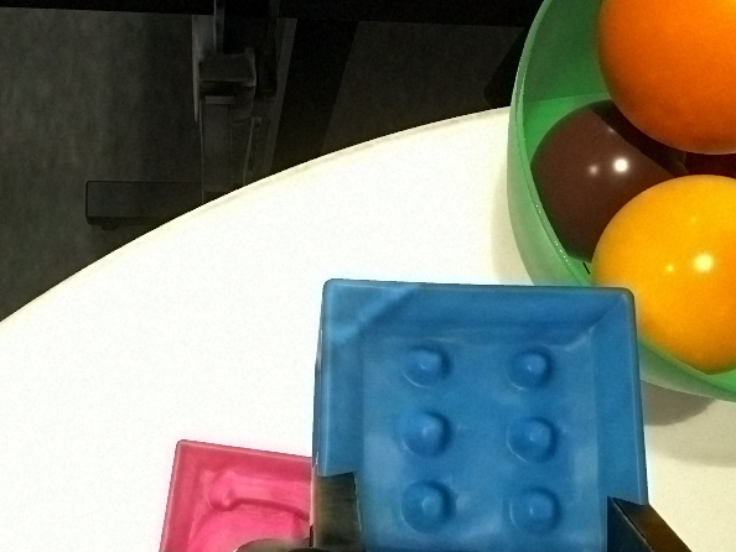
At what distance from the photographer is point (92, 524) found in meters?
0.284

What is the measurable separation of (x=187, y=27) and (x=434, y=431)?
4.892ft

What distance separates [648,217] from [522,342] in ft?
0.340

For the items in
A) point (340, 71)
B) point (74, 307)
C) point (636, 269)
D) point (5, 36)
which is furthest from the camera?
point (5, 36)

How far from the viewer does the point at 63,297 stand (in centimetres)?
30.5

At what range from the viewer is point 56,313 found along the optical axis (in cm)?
30.3

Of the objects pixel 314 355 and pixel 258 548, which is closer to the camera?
pixel 258 548

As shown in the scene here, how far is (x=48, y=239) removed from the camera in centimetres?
139.7

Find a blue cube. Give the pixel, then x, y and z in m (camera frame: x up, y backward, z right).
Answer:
[456,487], at (-0.036, -0.157, 0.015)

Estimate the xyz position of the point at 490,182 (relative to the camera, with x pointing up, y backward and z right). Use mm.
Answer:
(33, -344, 44)

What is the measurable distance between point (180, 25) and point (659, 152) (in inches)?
53.92

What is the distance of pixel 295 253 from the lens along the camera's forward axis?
1.061 feet

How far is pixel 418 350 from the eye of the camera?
0.540ft

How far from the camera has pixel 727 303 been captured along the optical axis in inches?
9.61

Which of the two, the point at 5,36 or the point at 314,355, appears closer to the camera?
the point at 314,355

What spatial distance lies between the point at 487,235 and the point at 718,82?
4.07 inches

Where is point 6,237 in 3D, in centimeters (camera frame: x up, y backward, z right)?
(5.9, -138.8, -54.8)

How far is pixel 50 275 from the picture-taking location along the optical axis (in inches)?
54.34
